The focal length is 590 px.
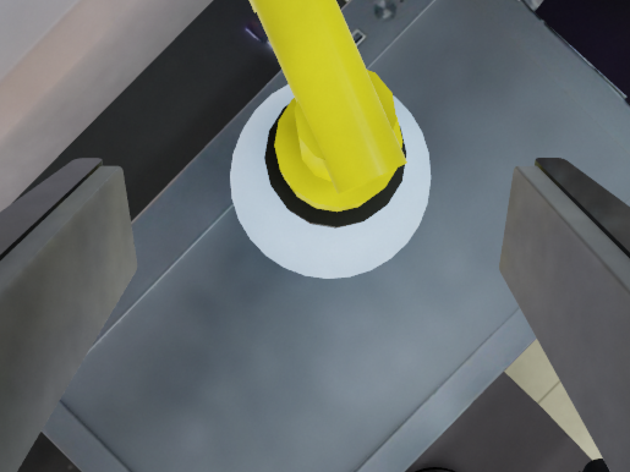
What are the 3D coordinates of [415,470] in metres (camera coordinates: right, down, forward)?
(0.189, 0.442, 1.110)

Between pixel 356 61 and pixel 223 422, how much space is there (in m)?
0.265

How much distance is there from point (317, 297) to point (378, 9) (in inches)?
6.40

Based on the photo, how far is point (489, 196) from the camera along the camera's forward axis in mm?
322

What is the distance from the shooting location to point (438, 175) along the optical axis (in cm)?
32.2

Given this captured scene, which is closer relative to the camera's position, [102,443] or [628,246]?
[628,246]

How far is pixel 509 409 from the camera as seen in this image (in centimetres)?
111.1

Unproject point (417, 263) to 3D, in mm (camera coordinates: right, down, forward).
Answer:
(56, 15, 322)

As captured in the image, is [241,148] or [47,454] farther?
[47,454]

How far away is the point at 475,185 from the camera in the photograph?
322mm

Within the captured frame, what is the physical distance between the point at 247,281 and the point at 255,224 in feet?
0.465

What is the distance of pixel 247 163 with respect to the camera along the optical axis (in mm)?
178

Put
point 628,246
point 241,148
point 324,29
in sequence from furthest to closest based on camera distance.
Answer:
point 241,148
point 324,29
point 628,246

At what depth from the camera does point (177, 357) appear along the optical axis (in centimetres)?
32.2

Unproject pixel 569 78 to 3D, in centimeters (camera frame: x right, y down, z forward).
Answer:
(13.9, -8.6, 32.3)

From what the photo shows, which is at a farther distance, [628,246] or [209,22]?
[209,22]

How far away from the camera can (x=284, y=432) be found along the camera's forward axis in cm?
32.1

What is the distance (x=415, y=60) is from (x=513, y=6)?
61 mm

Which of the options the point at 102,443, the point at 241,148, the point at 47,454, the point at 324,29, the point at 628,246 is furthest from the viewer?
the point at 47,454

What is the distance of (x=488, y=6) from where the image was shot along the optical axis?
323mm

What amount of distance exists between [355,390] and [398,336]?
0.124 ft

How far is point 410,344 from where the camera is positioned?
12.67 inches
